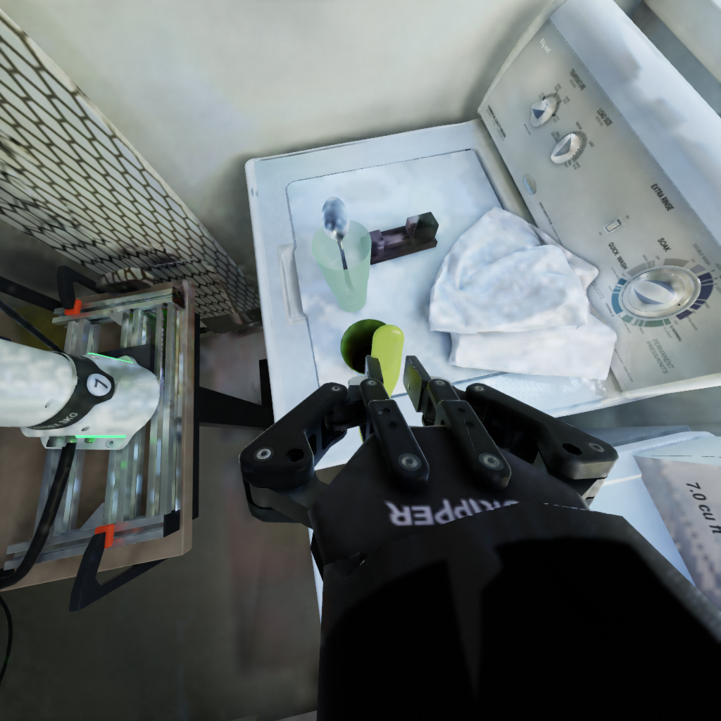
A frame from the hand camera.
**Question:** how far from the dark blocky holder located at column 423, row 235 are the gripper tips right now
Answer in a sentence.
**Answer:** The gap from the gripper tips to the dark blocky holder located at column 423, row 235 is around 38.2 cm.

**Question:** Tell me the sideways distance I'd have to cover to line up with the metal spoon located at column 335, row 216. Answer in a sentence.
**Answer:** To line the gripper up with the metal spoon located at column 335, row 216, it needs to move 3.9 cm left.

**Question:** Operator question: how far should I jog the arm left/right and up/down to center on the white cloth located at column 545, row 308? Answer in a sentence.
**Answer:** Centering the claw on the white cloth located at column 545, row 308 means moving it 24.6 cm right and 0.0 cm up.

